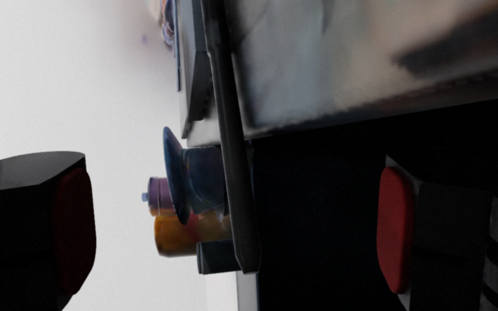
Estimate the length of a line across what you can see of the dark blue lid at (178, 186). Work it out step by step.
Actual size ≈ 20.0 cm
Edges: (169, 128), (184, 224)
Apparent size = √((184 - 169)² + (224 - 128)²) = 97 px
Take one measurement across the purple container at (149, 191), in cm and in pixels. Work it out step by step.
Actual size ≈ 9.9 cm
Edges: (149, 178), (151, 215)
Apparent size = √((151 - 149)² + (215 - 178)²) = 37 px
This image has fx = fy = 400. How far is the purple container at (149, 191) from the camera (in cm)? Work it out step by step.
Distance from the camera = focal length · actual size / apparent size = 400 · 9.9 / 37 = 107.0 cm
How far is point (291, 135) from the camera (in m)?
0.67
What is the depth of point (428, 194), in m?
0.10
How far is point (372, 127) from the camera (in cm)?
69.7
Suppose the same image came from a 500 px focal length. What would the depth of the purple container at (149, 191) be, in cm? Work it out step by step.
Distance from the camera = focal length · actual size / apparent size = 500 · 9.9 / 37 = 133.8 cm
